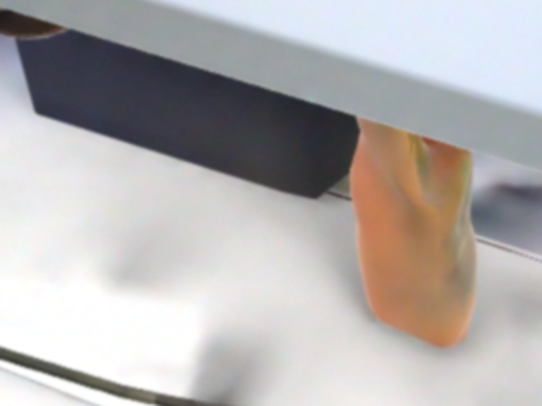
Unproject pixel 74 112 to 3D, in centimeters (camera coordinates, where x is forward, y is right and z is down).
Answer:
(161.8, -15.0, -6.9)

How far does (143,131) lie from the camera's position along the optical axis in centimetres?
159.0

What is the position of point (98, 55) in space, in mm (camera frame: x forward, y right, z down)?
(1549, -126, -108)

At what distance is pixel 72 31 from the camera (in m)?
1.543

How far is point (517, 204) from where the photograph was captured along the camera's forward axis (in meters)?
1.530

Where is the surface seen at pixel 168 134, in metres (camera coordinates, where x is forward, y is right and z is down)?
(1.577, -0.076, -0.051)

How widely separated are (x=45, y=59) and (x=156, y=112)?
0.096 m

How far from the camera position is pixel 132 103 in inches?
61.86

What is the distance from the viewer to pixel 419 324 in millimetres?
1414

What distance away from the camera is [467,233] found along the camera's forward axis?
1382mm

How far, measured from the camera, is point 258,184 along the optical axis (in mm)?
1567

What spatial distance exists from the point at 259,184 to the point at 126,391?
676 millimetres

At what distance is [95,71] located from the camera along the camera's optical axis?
1.565 m

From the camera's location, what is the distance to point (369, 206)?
1.371 m
